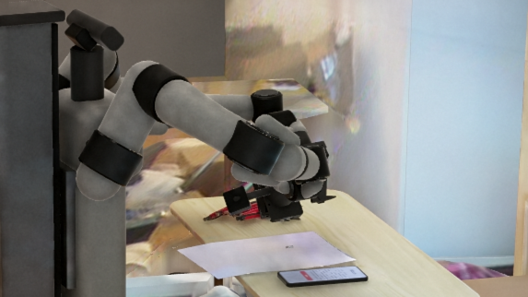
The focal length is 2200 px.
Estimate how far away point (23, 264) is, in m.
3.893
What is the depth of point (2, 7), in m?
3.809
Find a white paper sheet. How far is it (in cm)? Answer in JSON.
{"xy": [211, 260], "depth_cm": 420.5}
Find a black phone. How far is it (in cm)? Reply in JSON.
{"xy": [294, 277], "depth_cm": 409.2}
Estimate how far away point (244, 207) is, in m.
4.016
